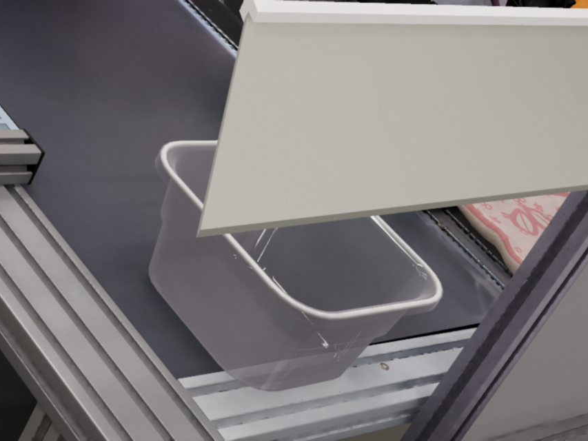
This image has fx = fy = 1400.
Operator: how far away is the spot at x=46, y=233 from the camera in this shot
Answer in cm. Tell me briefly.
Robot: Close to 101.3 cm.
Operator: Which is farther from the spot the photo was taken from, the spot at x=7, y=6 or the spot at x=164, y=388? Answer in a sentence.
Robot: The farther one is the spot at x=7, y=6.
Operator: Depth estimate for the spot at x=424, y=340, please. Answer in cm. Answer in a sentence.
Robot: The spot at x=424, y=340 sits about 113.1 cm away.
Operator: How far away does the spot at x=380, y=424 sit from the point where this was shot (cm)? Answer in a sentence.
Robot: It's 104.4 cm away.
Operator: Give me the depth of the spot at x=40, y=98. Answer in cm. Answer in a sentence.
Robot: It's about 115.8 cm away.
Operator: Distance, the spot at x=40, y=98 to the spot at x=46, y=233 (cm)? Tell me briefly.
Robot: Roughly 18.5 cm in a straight line.
Operator: Looking at this photo, what's the depth of the spot at x=387, y=408 (cm)? Tell me briefly.
Robot: Roughly 103.2 cm from the viewpoint.
